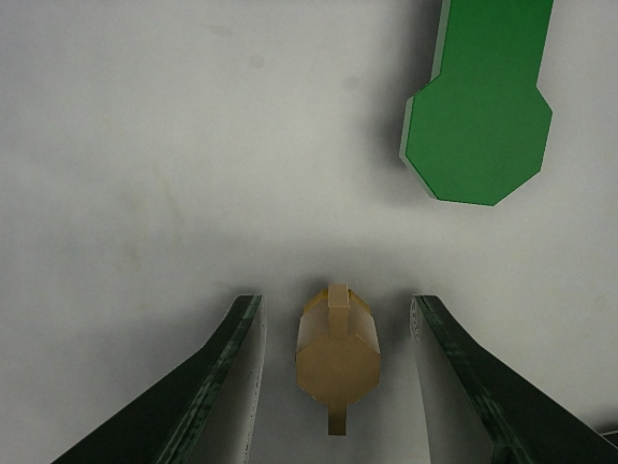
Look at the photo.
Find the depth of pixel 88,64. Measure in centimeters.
approx. 10.2 cm

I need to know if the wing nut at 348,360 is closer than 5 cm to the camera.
no

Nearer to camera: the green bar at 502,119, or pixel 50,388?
the green bar at 502,119

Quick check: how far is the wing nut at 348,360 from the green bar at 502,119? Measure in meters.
approx. 0.067 m

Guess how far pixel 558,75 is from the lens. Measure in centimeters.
approx. 9.4 cm

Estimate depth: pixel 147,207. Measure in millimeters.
approx. 113 mm

